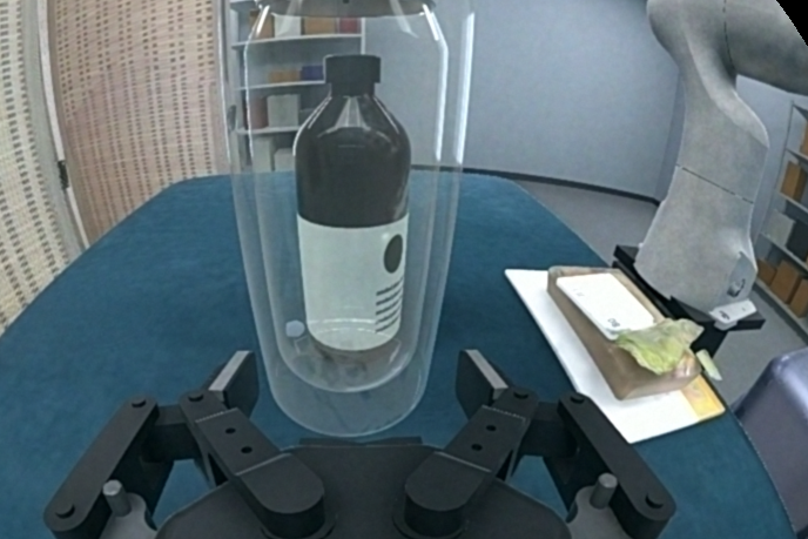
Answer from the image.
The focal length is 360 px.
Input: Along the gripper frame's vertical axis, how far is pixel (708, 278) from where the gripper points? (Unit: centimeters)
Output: up by 2.9 centimeters
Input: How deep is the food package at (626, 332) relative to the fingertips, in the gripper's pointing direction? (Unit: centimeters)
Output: 5.0 centimeters
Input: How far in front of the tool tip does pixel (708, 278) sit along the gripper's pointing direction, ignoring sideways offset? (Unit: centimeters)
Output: 10.8 centimeters
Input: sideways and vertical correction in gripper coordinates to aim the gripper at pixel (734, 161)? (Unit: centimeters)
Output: right by 37.6 centimeters, up by 15.6 centimeters
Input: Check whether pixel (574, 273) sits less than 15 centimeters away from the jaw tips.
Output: no
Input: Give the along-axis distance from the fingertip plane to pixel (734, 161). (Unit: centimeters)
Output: 7.8 centimeters
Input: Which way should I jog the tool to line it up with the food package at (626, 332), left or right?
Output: right
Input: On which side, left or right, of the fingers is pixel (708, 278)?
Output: right
